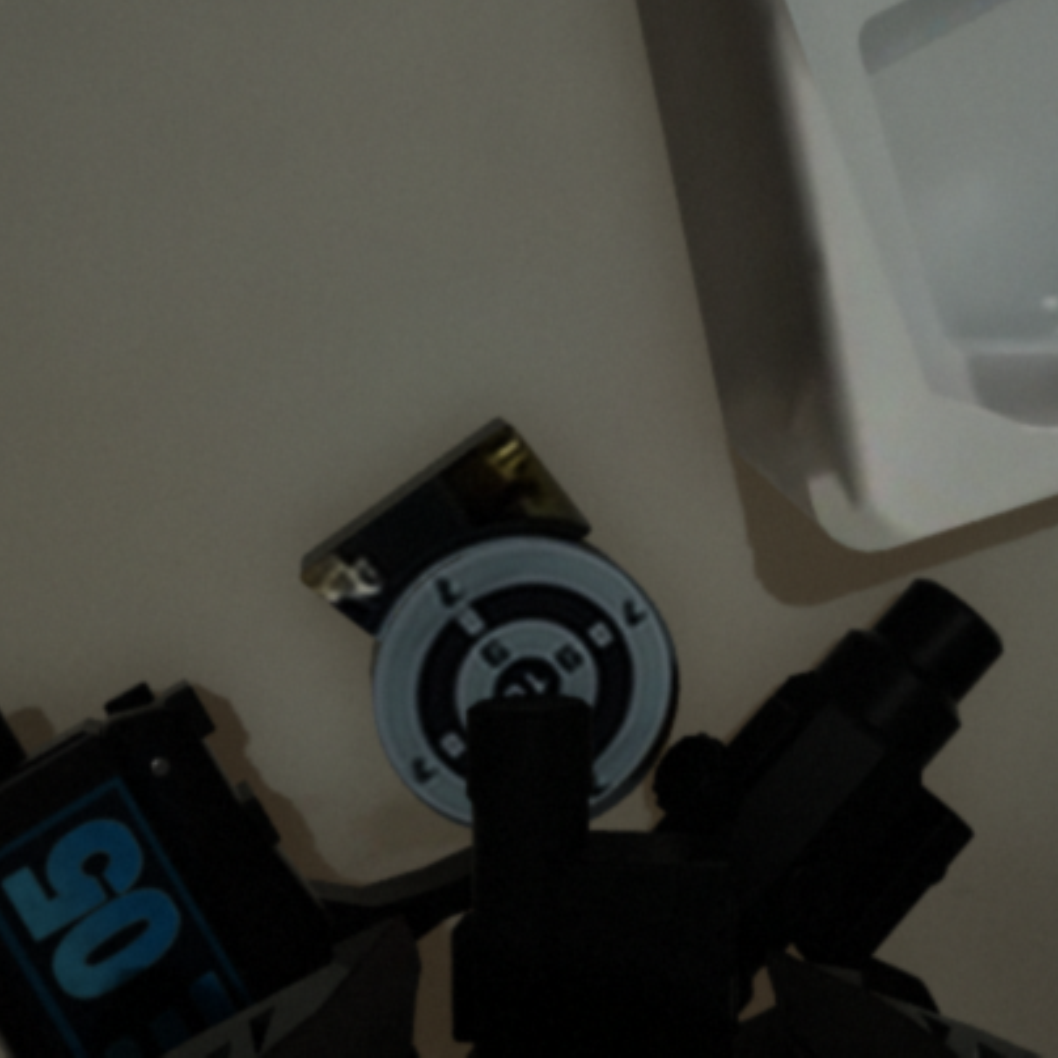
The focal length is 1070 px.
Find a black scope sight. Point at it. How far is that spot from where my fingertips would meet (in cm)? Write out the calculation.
Where the fingertips would meet: pixel (601, 965), depth: about 12.8 cm
Black scope sight: pixel (860, 802), depth: about 15.5 cm
Ahead = object depth - fingertip depth = 15.5 - 12.8 = 2.7 cm
Right of the fingertips: about 3.7 cm
Down from the fingertips: about -1.0 cm
Straight-line distance = sqrt(ahead^2 + right^2 + down^2) = sqrt(2.7^2 + 3.7^2 + (-1.0)^2) = 4.7 cm
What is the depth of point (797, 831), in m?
0.154
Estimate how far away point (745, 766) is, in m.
0.158
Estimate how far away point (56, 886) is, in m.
0.129
